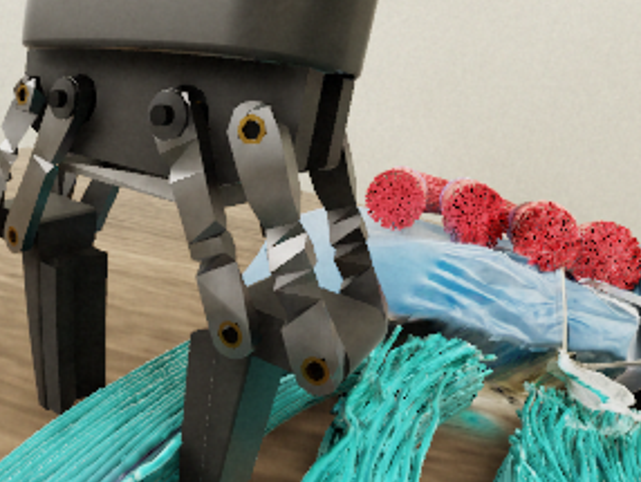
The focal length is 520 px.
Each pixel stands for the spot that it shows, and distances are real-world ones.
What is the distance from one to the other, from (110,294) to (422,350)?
18.9 centimetres

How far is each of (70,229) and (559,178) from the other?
0.746 m

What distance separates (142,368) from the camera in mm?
167

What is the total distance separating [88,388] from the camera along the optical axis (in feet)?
0.528

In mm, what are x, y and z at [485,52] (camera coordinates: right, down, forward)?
(240, -281, 702)

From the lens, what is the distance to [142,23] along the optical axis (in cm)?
9.4

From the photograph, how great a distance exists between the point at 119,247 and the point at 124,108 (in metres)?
0.290

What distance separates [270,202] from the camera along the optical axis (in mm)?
94

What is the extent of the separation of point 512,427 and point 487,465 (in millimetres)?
43

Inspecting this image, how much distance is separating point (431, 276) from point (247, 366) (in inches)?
7.48

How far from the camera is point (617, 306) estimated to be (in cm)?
26.8

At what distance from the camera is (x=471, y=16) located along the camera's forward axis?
0.690m

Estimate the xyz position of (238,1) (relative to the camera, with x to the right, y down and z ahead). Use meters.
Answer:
(-0.014, -0.043, 0.085)

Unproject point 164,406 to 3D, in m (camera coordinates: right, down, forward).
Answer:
(-0.046, 0.048, 0.140)

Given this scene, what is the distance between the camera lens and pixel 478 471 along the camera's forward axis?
0.204 meters

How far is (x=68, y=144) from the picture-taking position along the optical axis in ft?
0.388

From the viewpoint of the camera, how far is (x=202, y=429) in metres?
0.120
